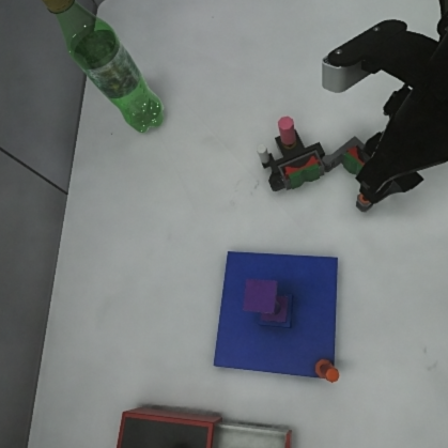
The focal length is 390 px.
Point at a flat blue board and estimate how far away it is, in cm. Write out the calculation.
Position in the image: (315, 320)
Endpoints: (273, 373), (280, 254)
Size in pixels = √((280 − 273)² + (373 − 254)²) = 119 px
Physical size ≈ 14.5 cm
Distance = focal length × physical size ÷ size in pixels = 390 × 14.5 ÷ 119 = 47.5 cm
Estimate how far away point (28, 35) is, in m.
0.56
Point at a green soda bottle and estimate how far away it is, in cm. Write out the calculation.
Position in the image: (119, 70)
Endpoints: (82, 70), (119, 39)
Size in pixels = √((119 − 82)² + (70 − 39)²) = 48 px
Physical size ≈ 6.0 cm
Distance = focal length × physical size ÷ size in pixels = 390 × 6.0 ÷ 48 = 48.8 cm
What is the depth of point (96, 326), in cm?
53.9
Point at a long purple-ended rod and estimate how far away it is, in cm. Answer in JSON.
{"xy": [253, 296], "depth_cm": 37.3}
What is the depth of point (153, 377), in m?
0.50
